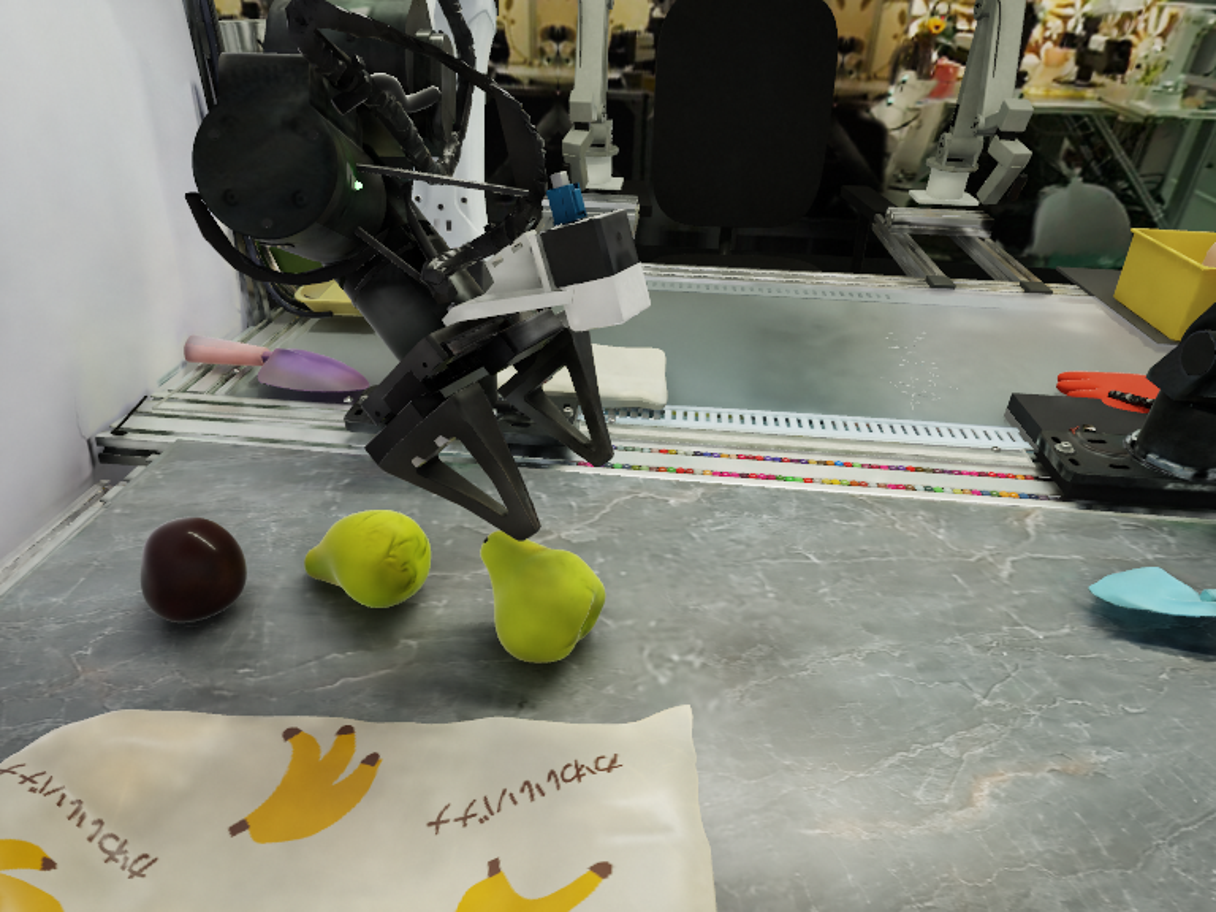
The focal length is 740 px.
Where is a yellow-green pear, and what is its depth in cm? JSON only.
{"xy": [376, 550], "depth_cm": 44.9}
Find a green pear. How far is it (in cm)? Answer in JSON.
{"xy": [556, 616], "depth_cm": 41.5}
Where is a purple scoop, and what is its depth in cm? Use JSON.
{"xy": [317, 368], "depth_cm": 73.7}
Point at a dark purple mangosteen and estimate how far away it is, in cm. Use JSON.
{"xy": [181, 564], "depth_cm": 43.8}
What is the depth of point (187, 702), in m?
0.416
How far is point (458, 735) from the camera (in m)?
0.348
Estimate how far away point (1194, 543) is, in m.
0.566
